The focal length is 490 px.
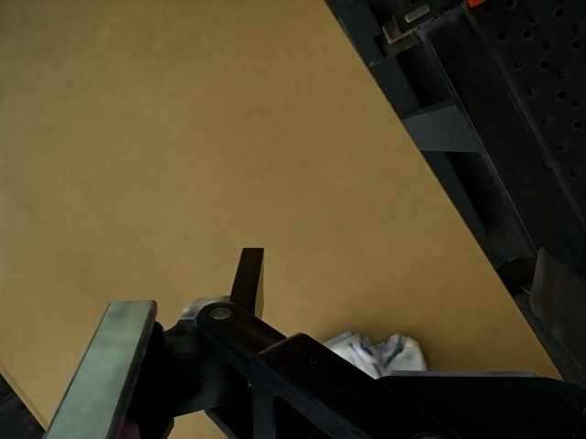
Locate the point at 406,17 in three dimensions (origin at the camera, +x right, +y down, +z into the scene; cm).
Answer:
(8.3, -14.7, 35.6)

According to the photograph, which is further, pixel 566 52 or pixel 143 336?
pixel 566 52

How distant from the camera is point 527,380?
93 millimetres

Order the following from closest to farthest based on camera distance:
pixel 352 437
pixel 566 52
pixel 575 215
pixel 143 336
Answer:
pixel 352 437, pixel 143 336, pixel 566 52, pixel 575 215

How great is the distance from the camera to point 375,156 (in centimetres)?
43.1

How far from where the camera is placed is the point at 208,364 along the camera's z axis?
0.108 meters

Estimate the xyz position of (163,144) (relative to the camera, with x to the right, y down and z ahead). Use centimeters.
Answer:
(-11.7, -6.7, 43.9)

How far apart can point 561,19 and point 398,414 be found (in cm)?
40.9

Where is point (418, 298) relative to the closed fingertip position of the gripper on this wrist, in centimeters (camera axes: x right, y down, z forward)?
(8.2, 6.0, 28.0)

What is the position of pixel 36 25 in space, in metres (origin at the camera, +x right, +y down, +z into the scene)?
(-0.226, -0.171, 0.428)

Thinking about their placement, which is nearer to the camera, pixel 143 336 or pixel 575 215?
pixel 143 336

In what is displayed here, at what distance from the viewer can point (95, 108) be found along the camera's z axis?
1.434 feet

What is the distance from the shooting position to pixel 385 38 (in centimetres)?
43.4

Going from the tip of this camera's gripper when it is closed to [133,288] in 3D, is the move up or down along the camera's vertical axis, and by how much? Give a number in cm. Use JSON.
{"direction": "down", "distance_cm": 5.2}

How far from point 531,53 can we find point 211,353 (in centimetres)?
38.4

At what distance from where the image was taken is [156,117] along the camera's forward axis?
436 mm

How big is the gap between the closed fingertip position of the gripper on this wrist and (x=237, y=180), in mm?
288

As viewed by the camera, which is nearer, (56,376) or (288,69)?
(288,69)

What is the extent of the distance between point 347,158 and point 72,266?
27.6 centimetres

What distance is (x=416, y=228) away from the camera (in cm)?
43.9

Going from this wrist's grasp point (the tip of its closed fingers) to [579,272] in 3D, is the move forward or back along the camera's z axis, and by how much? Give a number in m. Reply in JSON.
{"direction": "back", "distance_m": 0.035}

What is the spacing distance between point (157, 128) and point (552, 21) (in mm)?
338

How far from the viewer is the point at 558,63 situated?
387 millimetres

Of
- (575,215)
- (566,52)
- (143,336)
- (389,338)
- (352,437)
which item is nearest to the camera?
(352,437)

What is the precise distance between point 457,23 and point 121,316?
15.15 inches

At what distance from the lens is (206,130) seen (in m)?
0.435

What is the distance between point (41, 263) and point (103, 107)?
16.0 centimetres
